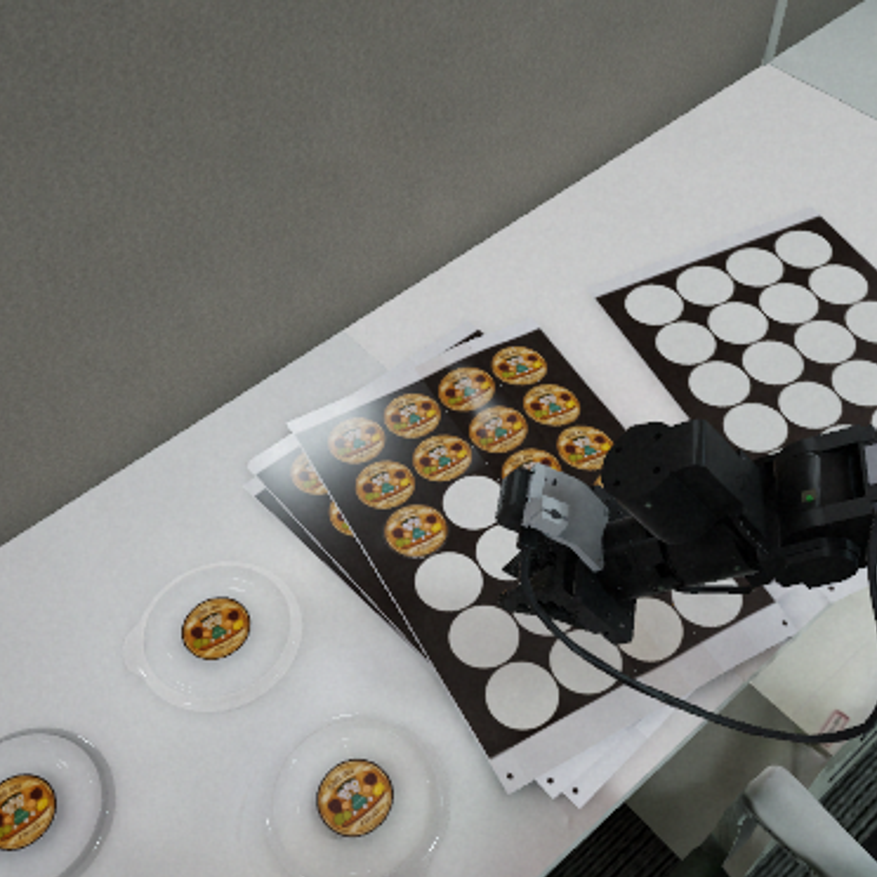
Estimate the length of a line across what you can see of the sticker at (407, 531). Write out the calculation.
Real span ~ 6.4 cm
Opposite edges: (381, 531), (447, 531)
Span in pixels = 447 - 381 = 66 px
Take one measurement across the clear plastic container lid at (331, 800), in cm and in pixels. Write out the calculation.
Real span ~ 15.3 cm
Opposite edges: (266, 787), (445, 823)
Span in pixels = sqrt((445 - 266)**2 + (823 - 787)**2) = 183 px
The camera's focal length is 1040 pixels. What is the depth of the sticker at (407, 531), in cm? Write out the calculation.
Distance from the camera = focal length * real span / span in pixels = 1040 * 6.4 / 66 = 100.8 cm
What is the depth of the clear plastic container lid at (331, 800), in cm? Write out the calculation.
Distance from the camera = focal length * real span / span in pixels = 1040 * 15.3 / 183 = 87.0 cm
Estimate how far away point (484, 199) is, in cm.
121.4
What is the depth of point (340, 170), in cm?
102.9
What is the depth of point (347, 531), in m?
1.020
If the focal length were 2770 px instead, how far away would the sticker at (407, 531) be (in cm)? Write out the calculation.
Distance from the camera = focal length * real span / span in pixels = 2770 * 6.4 / 66 = 268.6 cm
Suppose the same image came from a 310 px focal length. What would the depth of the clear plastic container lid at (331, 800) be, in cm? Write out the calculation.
Distance from the camera = focal length * real span / span in pixels = 310 * 15.3 / 183 = 25.9 cm
